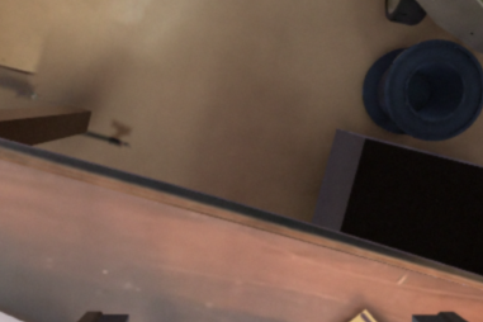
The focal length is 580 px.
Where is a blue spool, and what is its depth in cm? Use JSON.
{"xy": [424, 109], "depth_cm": 100.1}
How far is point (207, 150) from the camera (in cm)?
104.9
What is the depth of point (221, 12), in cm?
102.1
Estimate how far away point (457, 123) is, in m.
0.879
